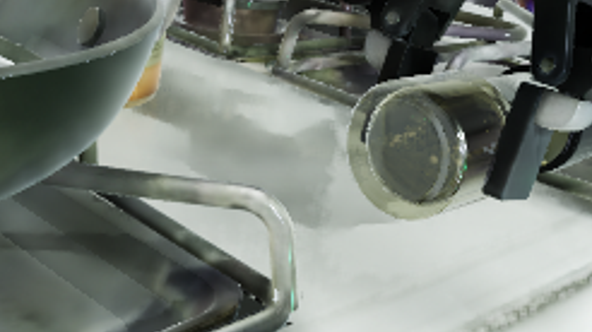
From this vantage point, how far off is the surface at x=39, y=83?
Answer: I'd estimate 18 centimeters.
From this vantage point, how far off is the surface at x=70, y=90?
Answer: I'd estimate 19 centimeters.
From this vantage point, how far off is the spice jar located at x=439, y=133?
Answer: I'd estimate 29 centimeters.
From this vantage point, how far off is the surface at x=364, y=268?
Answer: I'd estimate 31 centimeters.
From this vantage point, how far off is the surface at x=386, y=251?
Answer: I'd estimate 33 centimeters.
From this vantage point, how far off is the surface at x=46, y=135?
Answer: I'd estimate 19 centimeters.
